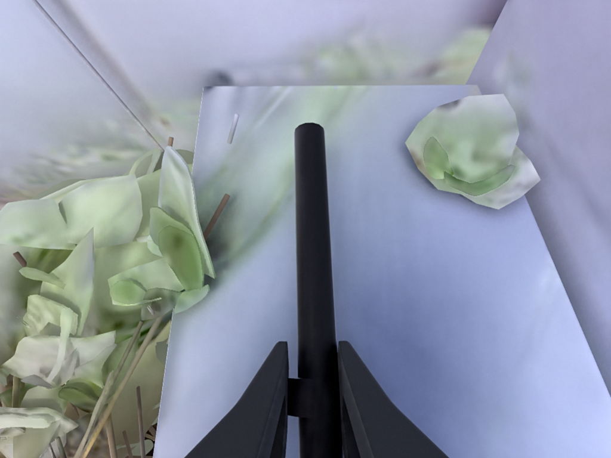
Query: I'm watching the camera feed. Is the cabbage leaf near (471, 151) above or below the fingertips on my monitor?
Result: above
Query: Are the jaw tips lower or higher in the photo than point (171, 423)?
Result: higher
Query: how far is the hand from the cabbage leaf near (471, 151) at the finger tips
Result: 0.131 metres
